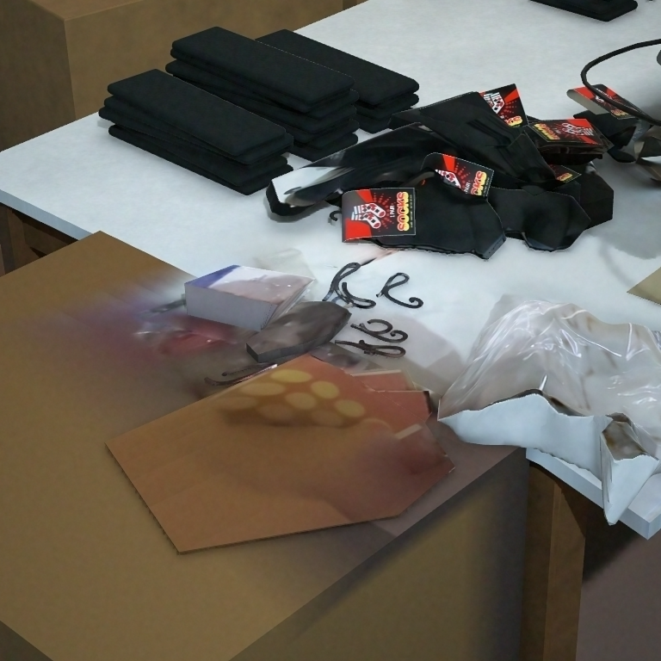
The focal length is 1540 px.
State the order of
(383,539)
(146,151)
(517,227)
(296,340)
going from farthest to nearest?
(146,151) > (517,227) > (296,340) > (383,539)

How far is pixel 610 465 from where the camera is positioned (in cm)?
125.0

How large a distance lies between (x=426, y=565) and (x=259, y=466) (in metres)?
0.168

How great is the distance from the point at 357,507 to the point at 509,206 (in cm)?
52.8

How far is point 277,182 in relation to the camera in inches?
67.80

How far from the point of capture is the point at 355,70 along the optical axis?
1.967 m

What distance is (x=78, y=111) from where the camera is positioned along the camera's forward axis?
2732mm

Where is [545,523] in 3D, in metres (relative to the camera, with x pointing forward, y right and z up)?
(1.408, 0.196, -0.177)

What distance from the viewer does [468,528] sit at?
134.9 centimetres

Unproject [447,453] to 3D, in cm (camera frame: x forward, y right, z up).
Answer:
(135.9, 10.3, -10.8)

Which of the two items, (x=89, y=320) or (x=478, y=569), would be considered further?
(x=89, y=320)

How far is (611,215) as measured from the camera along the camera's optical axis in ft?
5.653

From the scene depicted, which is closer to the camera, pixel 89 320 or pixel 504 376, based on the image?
pixel 504 376

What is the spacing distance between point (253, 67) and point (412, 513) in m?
0.776

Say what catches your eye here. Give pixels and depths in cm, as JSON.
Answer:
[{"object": "clear plastic bags", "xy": [583, 393], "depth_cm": 136.7}, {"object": "black sock", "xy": [324, 182], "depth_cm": 171.0}, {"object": "dotted brown cardboard sheet", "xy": [213, 458], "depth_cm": 135.3}]

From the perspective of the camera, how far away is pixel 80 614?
1.195 m

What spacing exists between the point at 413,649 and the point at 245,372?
31.1 centimetres

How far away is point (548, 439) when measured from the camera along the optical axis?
53.02 inches
